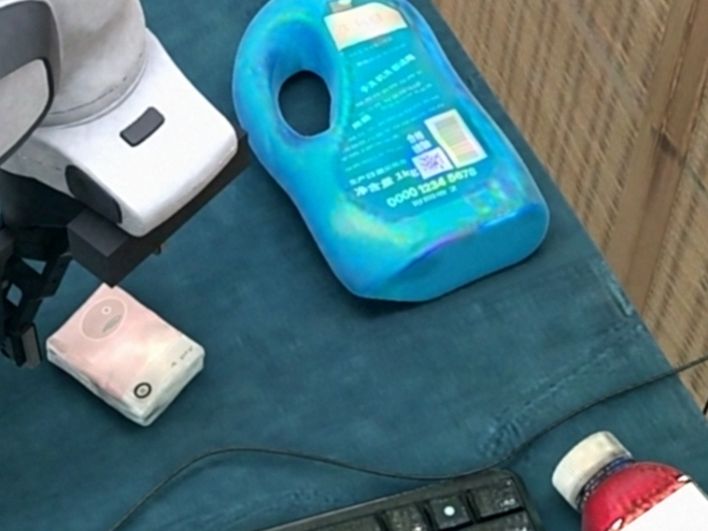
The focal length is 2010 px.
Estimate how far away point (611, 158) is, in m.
1.78
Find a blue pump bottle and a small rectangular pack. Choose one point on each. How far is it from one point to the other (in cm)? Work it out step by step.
Blue pump bottle: at (390, 232), depth ≈ 113.2 cm
Small rectangular pack: at (152, 374), depth ≈ 111.6 cm
Gap across the image ≈ 15.5 cm
Depth gap = 113.2 − 111.6 = 1.6 cm
Distance = √(gap across the image² + depth gap²) = √(15.5² + 1.6²) = 15.6 cm
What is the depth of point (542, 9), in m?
1.86
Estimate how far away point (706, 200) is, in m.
1.63
